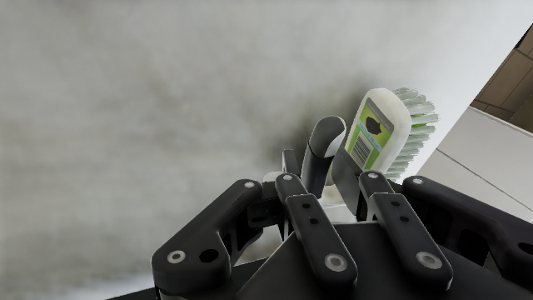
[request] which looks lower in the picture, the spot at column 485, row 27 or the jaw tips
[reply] the jaw tips
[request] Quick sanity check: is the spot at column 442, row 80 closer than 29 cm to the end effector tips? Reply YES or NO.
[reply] YES
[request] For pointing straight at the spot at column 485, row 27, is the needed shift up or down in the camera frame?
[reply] up
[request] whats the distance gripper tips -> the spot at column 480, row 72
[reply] 16.6 cm
